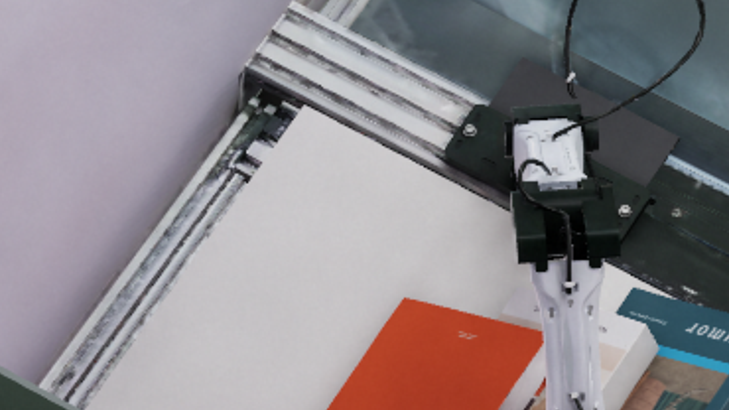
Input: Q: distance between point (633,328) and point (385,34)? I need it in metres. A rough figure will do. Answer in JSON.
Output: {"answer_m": 0.5}
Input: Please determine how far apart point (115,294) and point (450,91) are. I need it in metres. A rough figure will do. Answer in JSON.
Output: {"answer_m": 0.4}
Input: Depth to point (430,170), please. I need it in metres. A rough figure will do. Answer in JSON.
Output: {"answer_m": 4.3}
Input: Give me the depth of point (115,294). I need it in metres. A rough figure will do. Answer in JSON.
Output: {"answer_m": 4.2}
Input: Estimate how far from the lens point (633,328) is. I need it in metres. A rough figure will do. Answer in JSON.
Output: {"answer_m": 4.0}
